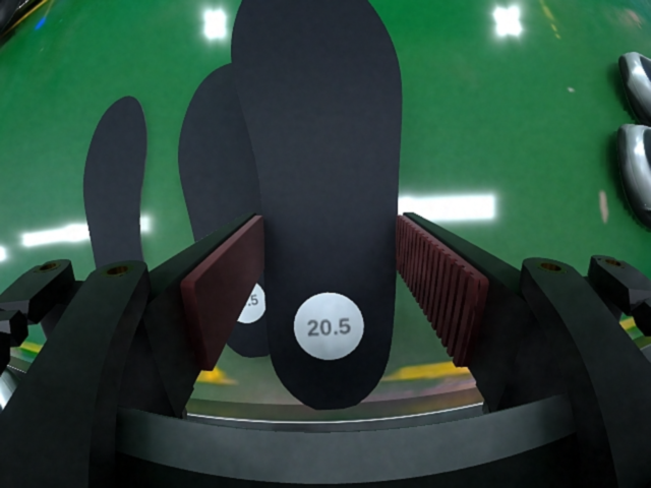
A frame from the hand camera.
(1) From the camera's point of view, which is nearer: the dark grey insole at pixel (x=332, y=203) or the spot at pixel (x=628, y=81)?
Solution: dark grey insole at pixel (x=332, y=203)
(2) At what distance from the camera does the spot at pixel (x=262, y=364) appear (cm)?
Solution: 19.8
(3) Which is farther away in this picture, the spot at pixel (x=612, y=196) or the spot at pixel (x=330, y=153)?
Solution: spot at pixel (x=612, y=196)
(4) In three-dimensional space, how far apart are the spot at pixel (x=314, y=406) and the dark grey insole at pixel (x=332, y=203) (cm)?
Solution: 8.9
